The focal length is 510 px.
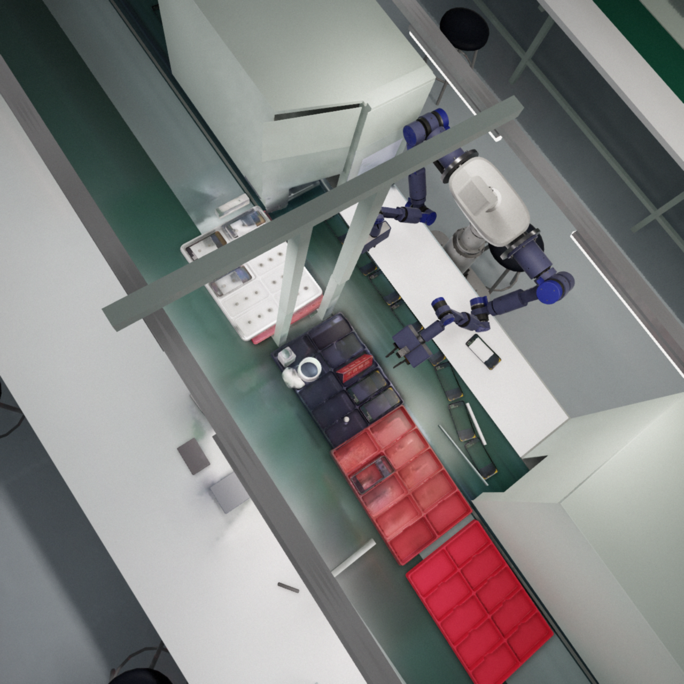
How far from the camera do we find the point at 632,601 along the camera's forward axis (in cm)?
144.9

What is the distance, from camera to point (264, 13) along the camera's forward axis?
182.2 centimetres

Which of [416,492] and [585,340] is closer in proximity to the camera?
[416,492]

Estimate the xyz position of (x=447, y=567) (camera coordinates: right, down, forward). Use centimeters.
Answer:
(41.4, 89.1, 201.5)

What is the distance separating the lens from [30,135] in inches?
45.31

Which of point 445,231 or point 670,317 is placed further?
point 445,231

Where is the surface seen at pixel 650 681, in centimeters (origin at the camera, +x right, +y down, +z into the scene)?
(97.3, 106.9, 161.0)

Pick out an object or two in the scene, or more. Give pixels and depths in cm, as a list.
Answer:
- dark compartment tray (342, 341): 220.8 cm
- red compartment tray (390, 504): 204.3 cm

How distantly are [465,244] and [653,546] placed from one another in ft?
4.564

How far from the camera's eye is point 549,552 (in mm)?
1734

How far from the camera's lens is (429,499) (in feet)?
6.820

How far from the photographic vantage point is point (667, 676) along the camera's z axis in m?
1.505

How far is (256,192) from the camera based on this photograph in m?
2.318

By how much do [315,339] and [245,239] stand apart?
108.9cm

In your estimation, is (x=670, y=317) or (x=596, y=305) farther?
(x=596, y=305)

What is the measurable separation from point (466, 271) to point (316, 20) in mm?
1514

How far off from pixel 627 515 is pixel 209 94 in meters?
2.202

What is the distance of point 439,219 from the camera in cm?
337.0
